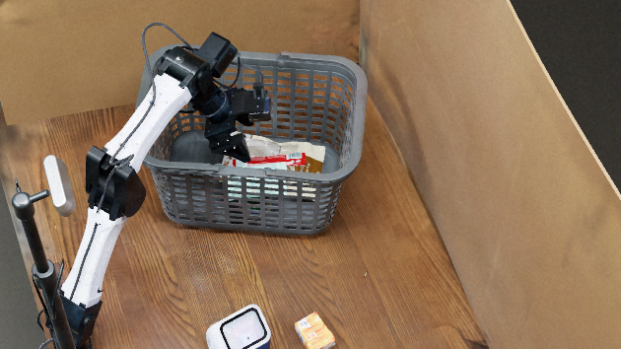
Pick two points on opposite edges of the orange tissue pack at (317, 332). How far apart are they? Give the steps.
Real size ~ 5.5 cm
Edges: (302, 341), (327, 327)
Apparent size = sqrt((327 - 302)**2 + (341 - 327)**2) = 29 px
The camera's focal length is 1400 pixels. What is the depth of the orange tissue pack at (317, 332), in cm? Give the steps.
Distance = focal length * real size / apparent size = 1400 * 5.5 / 29 = 265.5 cm
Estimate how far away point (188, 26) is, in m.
2.89
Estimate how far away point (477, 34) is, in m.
2.31
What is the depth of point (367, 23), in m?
2.90
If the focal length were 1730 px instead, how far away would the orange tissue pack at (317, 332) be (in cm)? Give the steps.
Distance = focal length * real size / apparent size = 1730 * 5.5 / 29 = 328.1 cm
